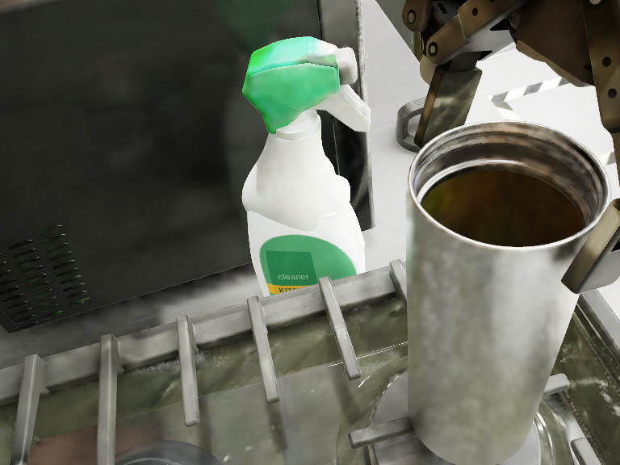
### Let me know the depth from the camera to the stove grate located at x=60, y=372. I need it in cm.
44.0 cm

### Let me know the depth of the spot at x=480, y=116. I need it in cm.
204.8 cm

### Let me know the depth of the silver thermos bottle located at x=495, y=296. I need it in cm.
21.2 cm

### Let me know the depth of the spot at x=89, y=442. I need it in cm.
45.3 cm

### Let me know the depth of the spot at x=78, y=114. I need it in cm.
40.5 cm

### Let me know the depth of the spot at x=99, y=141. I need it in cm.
42.4 cm

